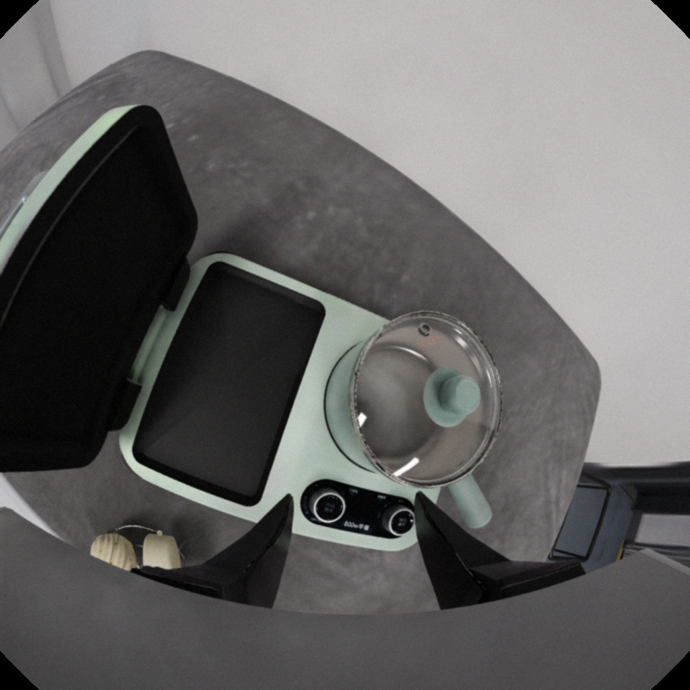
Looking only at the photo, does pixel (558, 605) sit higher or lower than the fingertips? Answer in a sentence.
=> In the photo, pixel (558, 605) appears lower than the fingertips.
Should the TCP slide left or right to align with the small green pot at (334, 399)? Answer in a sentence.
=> Relative to my fingers, the small green pot at (334, 399) is on my left.
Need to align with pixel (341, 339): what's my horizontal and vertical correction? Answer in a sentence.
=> Relative to where the gripper currently aims, pixel (341, 339) lies 0.008 m to the left and 0.027 m up.
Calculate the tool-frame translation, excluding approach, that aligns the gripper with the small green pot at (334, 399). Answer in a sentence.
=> Move the gripper 0.014 m to the left and 0.015 m down.
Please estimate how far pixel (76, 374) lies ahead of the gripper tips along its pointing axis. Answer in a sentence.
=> Along where the gripper points, the separation between its tips and pixel (76, 374) is 0.054 m.
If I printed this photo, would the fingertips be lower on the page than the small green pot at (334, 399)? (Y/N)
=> Y.
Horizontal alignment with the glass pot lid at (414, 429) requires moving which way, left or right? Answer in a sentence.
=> In this image, the glass pot lid sits on the gripper's right.
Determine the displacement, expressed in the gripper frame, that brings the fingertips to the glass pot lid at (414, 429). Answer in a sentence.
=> Move 0.049 m to the right, 0.017 m down and 0.101 m forward.
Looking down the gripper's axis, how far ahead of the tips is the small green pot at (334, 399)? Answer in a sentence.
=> The approach depth from the fingertips to the small green pot at (334, 399) is about 0.156 m.
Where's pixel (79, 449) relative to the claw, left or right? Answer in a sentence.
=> With respect to the fingers, pixel (79, 449) is located on the left.
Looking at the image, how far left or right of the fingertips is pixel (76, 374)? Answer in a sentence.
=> In the left-right direction, pixel (76, 374) is displaced from the claw by 0.206 m to the left.
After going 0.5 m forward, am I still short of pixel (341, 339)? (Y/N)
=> N
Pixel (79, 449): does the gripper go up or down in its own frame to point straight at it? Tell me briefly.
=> Move the gripper down.
